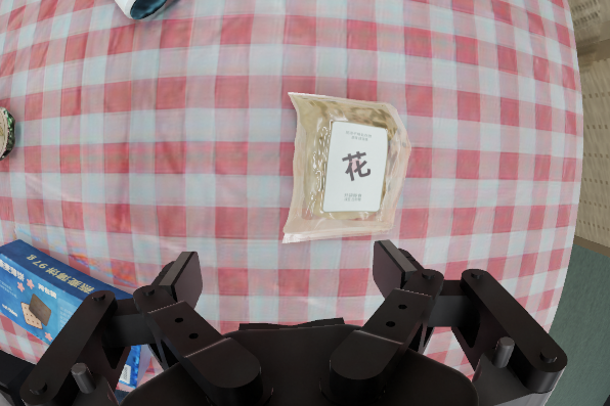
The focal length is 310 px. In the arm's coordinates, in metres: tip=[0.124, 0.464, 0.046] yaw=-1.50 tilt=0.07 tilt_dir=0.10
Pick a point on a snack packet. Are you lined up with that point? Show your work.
Snack packet: pixel (331, 187)
Where the gripper would land: (283, 206)
Offset right in the image ≈ 0.037 m
Offset up in the image ≈ 0.023 m
Image right, in the arm's axes = (cos(yaw), sin(yaw)) = (cos(-1.50), sin(-1.50)) = (0.071, -0.997)
Image up, in the arm's axes = (-sin(yaw), cos(yaw)) = (0.997, 0.071)
Move = offset right * image right + offset up * image up = 0.037 * (0.071, -0.997) + 0.023 * (0.997, 0.071) = (0.026, -0.035) m
Goal = tip + move = (0.124, 0.464) + (0.026, -0.035) = (0.150, 0.429) m
Distance to move = sqrt(0.026^2 + (-0.035)^2) = 0.044 m
Lined up (within 0.02 m)? 0.044 >= 0.02, so no
